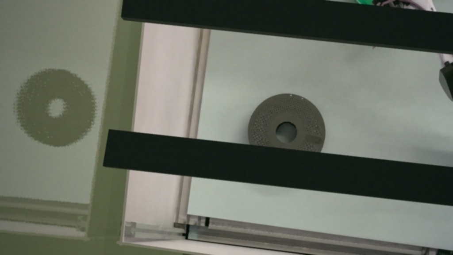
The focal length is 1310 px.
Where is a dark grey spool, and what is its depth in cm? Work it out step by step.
Location: (283, 103)
Edge pixels: (250, 117), (324, 125)
Apparent span = sqrt((324 - 250)**2 + (125 - 117)**2) = 74 px
Actual span ~ 19.2 cm
Depth = focal length * actual span / apparent span = 1310 * 19.2 / 74 = 339.9 cm
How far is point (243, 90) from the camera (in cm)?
346.0
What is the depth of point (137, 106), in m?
2.531
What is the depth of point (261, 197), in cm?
343.3
